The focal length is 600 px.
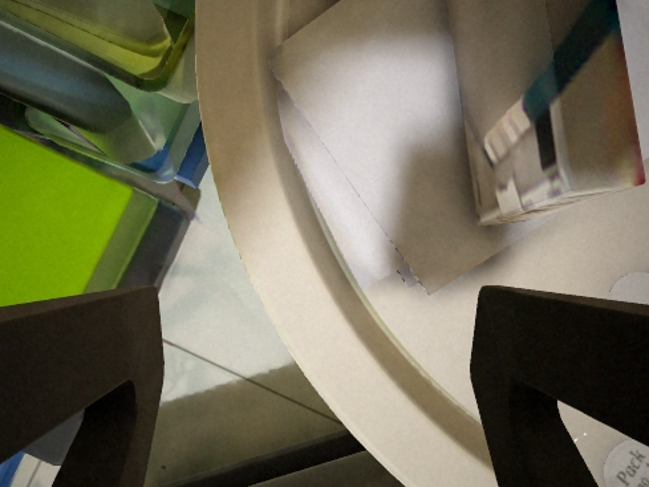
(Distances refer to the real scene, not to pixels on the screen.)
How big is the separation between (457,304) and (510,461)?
0.175 metres

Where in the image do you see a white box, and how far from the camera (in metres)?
(564, 65), 0.158 metres

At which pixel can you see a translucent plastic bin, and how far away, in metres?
[169,80], 0.252 metres

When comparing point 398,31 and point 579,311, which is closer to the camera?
point 579,311

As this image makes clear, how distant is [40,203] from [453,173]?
1.461 feet

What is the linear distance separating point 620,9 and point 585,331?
23.9 cm

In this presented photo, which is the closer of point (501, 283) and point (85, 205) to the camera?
point (501, 283)

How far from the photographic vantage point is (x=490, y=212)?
0.724ft

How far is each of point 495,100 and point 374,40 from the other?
6.4cm

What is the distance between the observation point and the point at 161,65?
0.926 feet

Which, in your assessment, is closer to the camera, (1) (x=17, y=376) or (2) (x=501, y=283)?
(1) (x=17, y=376)

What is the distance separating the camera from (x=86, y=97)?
0.873 feet

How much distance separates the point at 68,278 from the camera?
548mm

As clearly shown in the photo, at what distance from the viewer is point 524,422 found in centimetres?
7.1

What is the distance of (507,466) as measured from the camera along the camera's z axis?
0.072m

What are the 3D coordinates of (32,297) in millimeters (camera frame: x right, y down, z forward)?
(-270, 50, 546)

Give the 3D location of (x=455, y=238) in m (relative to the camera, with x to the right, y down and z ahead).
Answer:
(0.051, -0.002, 0.237)

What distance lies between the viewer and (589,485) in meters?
0.066

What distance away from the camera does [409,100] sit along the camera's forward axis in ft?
0.789
